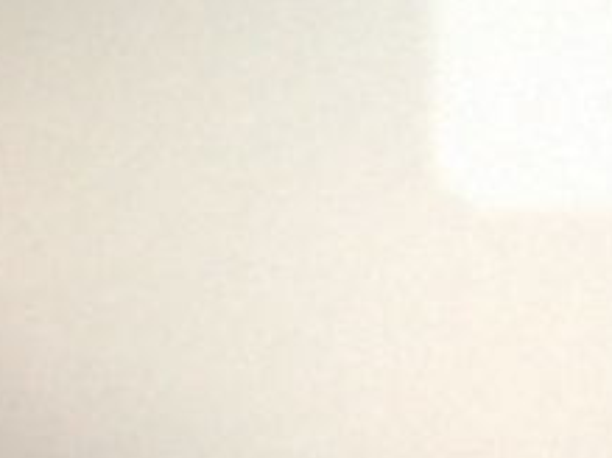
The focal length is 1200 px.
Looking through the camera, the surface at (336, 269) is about 0.13 metres away.
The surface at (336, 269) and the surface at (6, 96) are 0.04 metres apart.
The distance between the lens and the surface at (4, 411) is 0.14 metres.
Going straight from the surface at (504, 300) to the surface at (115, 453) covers 0.05 metres.
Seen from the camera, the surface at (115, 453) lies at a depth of 0.14 metres.
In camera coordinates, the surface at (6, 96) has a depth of 0.14 metres.
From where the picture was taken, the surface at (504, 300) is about 0.13 metres away.
